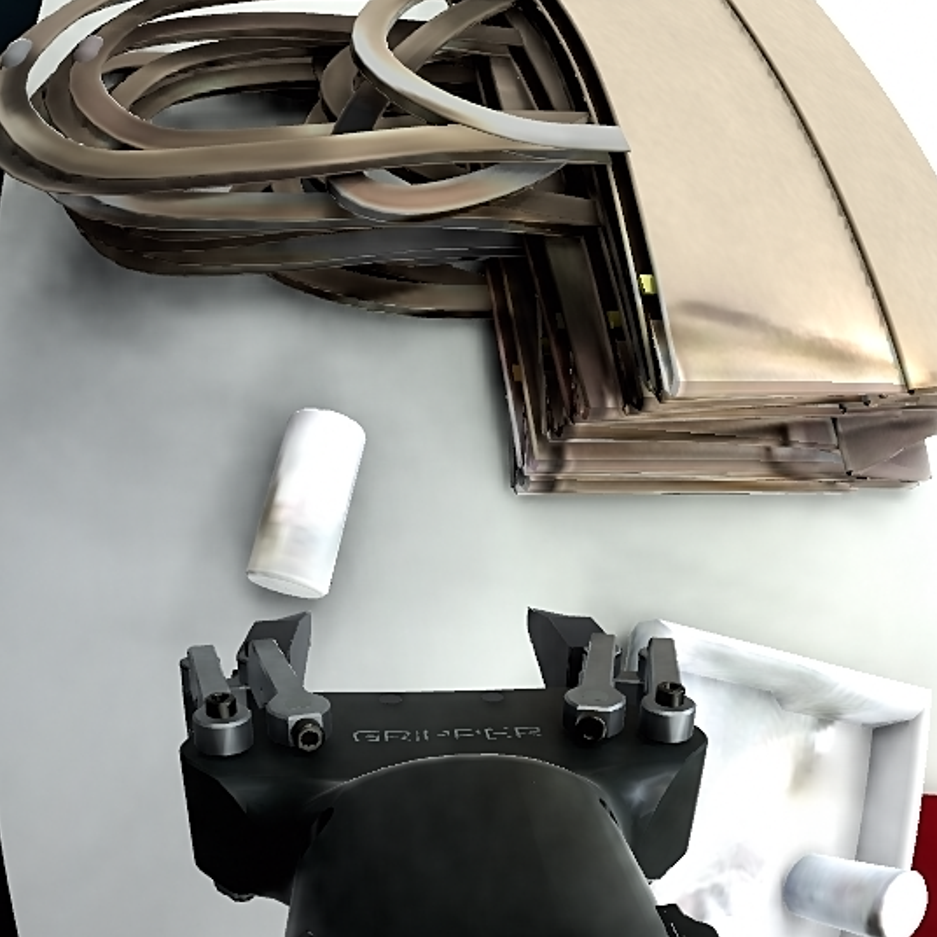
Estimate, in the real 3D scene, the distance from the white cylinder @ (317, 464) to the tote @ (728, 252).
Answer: About 0.201 meters, straight-line.
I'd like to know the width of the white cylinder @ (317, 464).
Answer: Looks like 0.035 meters.
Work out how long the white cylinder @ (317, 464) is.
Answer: Roughly 0.080 meters.
